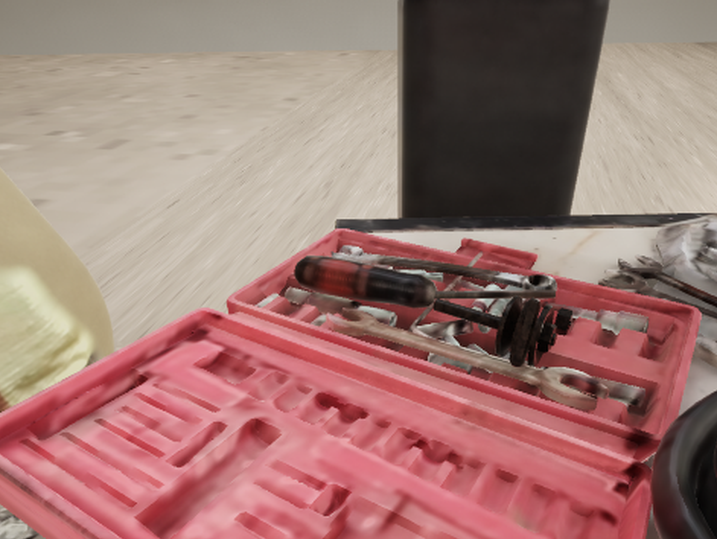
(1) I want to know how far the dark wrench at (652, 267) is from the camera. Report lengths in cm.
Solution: 36 centimetres.
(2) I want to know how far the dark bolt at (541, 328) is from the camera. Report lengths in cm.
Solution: 25 centimetres.
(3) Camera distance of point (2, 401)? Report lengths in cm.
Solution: 104 centimetres.
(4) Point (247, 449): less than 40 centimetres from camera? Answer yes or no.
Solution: Yes.
